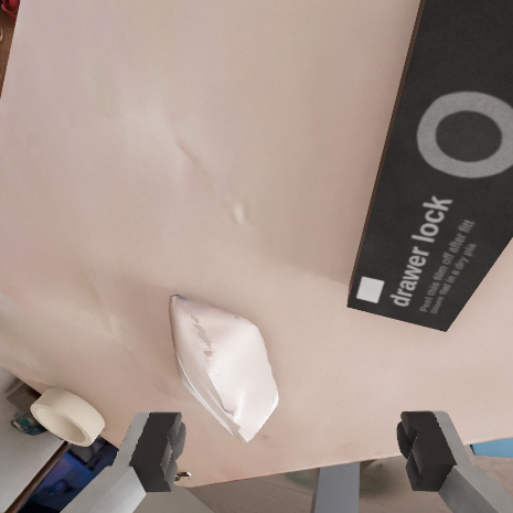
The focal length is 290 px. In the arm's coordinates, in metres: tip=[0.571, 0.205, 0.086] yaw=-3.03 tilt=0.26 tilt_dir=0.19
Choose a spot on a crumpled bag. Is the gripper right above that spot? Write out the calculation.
Crumpled bag: pixel (223, 364)
Where the gripper would land: (325, 273)
Offset right in the picture ≈ -0.052 m
Offset up in the picture ≈ -0.045 m
Picture right, in the arm's axes = (cos(yaw), sin(yaw)) = (cos(-3.03), sin(-3.03)) = (-0.994, -0.111)
Picture up, in the arm's axes = (-sin(yaw), cos(yaw)) = (0.111, -0.994)
Move = offset right × picture right + offset up × picture up = -0.052 × (-0.994, -0.111) + (-0.045) × (0.111, -0.994) = (0.047, 0.051) m
New position = tip + move = (0.571, 0.205) + (0.047, 0.051) = (0.618, 0.256) m
Distance to move = √(0.047² + 0.051²) = 0.069 m
Lined up (within 0.02 m)? 0.069 ≥ 0.02, so no
